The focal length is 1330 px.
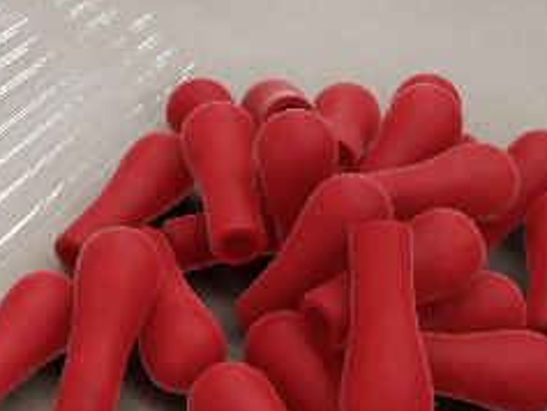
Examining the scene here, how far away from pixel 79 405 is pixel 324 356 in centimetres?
4.3

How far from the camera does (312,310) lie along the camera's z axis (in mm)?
235

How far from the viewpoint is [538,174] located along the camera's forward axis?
27.6 cm

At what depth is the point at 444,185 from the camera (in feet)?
0.82

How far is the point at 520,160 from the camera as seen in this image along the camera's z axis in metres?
0.28

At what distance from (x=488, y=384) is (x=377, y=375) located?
0.03 meters

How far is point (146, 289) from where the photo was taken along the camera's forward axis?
234 millimetres

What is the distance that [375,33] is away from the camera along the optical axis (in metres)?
0.33

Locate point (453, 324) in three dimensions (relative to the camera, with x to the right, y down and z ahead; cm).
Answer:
(3.3, 2.2, 24.4)

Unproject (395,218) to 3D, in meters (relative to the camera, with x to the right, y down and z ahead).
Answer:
(0.022, 0.002, 0.246)

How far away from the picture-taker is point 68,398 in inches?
8.86

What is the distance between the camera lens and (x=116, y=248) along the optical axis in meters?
0.23

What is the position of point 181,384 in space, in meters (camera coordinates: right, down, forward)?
(-0.016, 0.031, 0.234)

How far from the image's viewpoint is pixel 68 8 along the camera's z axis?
32.9cm

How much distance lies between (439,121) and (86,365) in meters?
0.09
